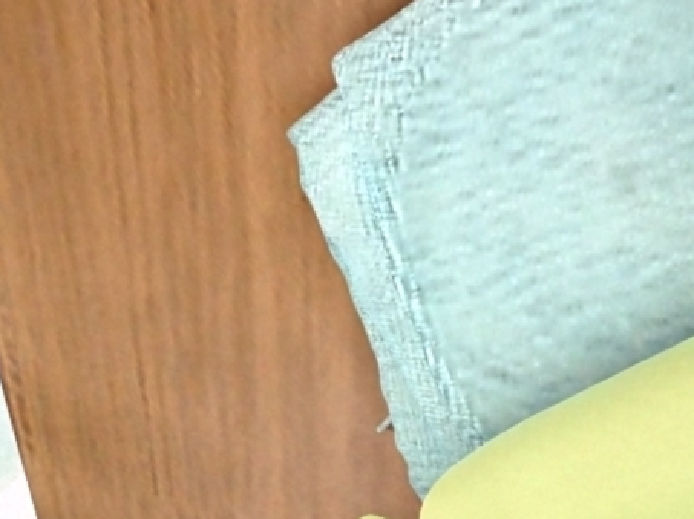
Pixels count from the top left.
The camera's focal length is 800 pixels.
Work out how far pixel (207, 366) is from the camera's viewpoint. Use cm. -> The camera is separated from pixel (207, 366) by 12.8 cm.
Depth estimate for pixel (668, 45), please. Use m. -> From where the picture was taken, pixel (668, 45) is about 0.074 m away.
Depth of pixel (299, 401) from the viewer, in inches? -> Looking through the camera, pixel (299, 401) is about 4.8 in away.
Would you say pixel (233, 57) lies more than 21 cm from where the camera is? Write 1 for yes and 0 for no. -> 0
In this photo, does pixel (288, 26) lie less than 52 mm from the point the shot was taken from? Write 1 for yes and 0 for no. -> 0
